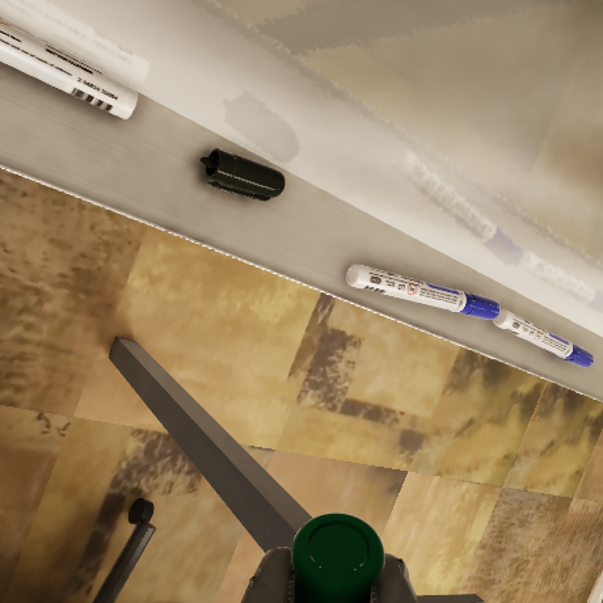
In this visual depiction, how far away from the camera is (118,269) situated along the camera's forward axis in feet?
3.662

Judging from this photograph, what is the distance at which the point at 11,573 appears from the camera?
1.148m

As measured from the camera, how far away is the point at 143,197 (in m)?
0.285

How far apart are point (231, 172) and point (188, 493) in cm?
117.2

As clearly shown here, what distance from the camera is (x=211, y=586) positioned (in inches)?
56.12

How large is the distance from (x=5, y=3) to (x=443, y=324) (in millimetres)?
324

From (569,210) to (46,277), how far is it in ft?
3.361

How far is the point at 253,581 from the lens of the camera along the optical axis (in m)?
0.083

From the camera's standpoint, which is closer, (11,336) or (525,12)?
(525,12)

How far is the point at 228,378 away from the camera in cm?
130.6

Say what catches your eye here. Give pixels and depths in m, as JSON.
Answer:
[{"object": "blue marker", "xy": [354, 274], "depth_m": 0.355}, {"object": "black cap", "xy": [227, 168], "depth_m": 0.288}]

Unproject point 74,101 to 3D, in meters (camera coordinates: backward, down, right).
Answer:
(-0.259, -0.089, -0.101)

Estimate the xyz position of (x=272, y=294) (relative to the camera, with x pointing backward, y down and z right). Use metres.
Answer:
(-1.313, -0.016, -0.067)

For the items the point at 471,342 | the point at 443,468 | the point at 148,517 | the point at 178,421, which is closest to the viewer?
the point at 471,342

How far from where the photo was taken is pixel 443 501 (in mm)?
1844

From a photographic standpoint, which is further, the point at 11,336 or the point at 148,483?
the point at 148,483

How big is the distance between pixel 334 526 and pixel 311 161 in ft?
0.668

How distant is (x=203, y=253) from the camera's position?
1.202 metres
